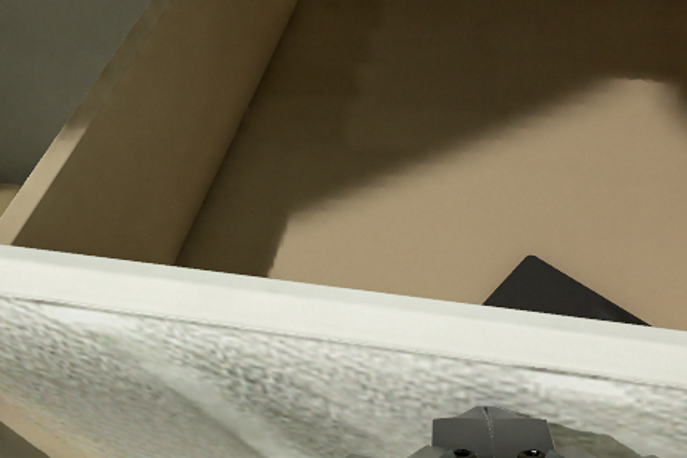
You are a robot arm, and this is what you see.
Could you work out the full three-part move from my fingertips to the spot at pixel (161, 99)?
The TCP reaches the spot at pixel (161, 99) after a tool-frame translation of 13.3cm left, 9.3cm up and 13.8cm forward.
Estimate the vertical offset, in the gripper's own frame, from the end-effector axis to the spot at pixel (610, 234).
The TCP, moving up or down in the gripper frame to center on the spot at pixel (610, 234), needs to go 3.1cm up.
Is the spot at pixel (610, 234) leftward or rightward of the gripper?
In this image, the spot at pixel (610, 234) sits on the gripper's right.
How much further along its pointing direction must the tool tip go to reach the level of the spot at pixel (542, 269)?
Counting only the direction the gripper points, the spot at pixel (542, 269) is ahead of the jaw tips by 16.3cm.
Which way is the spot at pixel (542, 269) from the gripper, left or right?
In this image, the spot at pixel (542, 269) sits on the gripper's right.
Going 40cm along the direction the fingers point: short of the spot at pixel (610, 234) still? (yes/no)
no
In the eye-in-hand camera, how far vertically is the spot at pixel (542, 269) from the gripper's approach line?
Seen from the wrist camera, the spot at pixel (542, 269) sits off the gripper axis vertically, at 1.7cm up.
